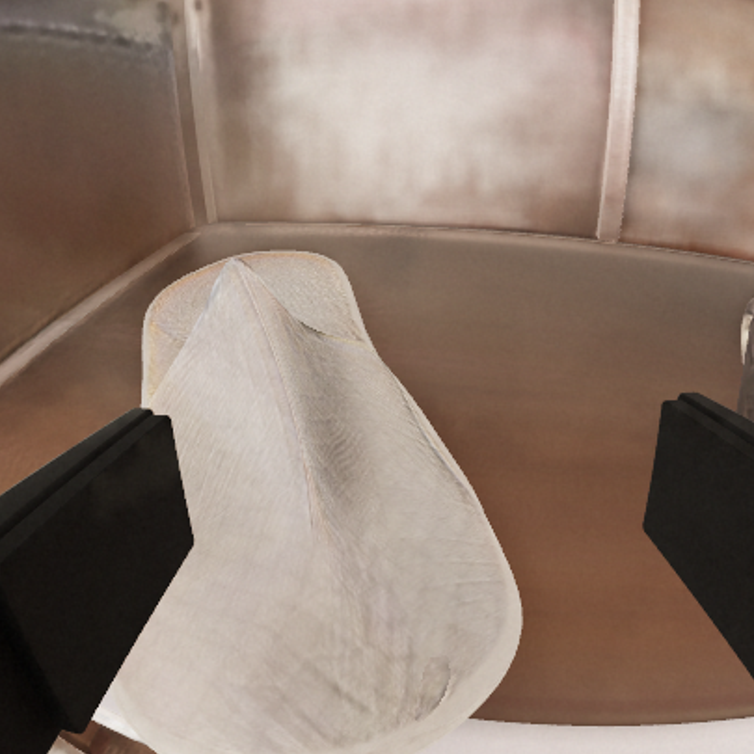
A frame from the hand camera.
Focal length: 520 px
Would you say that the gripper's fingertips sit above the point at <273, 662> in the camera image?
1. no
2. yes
2
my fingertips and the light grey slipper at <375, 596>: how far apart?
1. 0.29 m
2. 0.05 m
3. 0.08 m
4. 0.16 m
2
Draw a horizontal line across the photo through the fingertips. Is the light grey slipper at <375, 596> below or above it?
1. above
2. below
2
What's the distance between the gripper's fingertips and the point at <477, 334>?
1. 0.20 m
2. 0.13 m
1
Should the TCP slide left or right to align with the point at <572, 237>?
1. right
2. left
1
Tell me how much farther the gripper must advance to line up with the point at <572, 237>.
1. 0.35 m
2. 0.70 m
1
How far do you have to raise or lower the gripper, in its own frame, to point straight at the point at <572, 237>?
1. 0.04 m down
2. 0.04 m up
2
